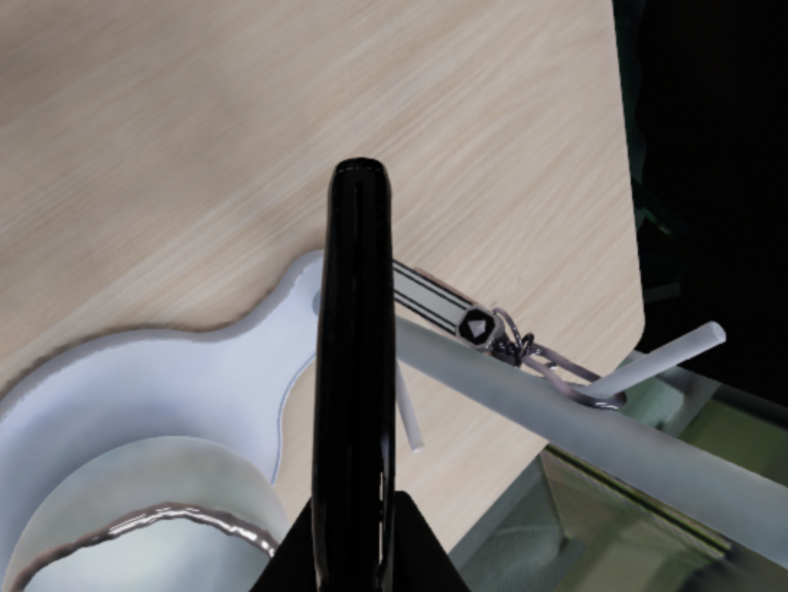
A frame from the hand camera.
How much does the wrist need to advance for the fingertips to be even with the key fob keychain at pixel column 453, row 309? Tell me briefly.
Approx. 0.147 metres.
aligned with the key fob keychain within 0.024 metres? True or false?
False
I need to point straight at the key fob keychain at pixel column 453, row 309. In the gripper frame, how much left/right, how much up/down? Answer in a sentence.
It's 0.042 metres right and 0.026 metres down in the gripper's frame.
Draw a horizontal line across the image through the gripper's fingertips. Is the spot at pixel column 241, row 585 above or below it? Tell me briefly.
In the image, the spot at pixel column 241, row 585 is below the gripper's fingertips.
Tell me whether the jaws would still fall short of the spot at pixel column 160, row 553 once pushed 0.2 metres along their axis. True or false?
False
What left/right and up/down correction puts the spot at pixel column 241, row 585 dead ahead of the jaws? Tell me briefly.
Just 0.064 metres left and 0.190 metres down.
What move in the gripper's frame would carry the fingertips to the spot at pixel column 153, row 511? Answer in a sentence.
Measured from the fingertips in gripper coordinates, the spot at pixel column 153, row 511 lies 0.081 metres left, 0.084 metres down and 0.082 metres forward.
